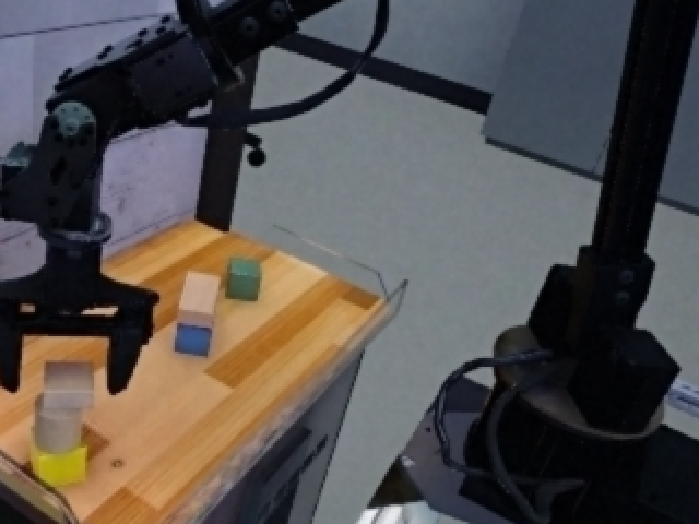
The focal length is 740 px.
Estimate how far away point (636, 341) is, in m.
0.406
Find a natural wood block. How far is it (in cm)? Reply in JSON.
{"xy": [62, 387], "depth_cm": 44.3}
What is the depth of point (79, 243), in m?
0.386
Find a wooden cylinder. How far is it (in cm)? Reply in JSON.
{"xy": [64, 429], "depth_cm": 44.6}
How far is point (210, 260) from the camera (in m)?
0.751
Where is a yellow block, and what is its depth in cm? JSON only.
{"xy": [73, 459], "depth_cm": 46.7}
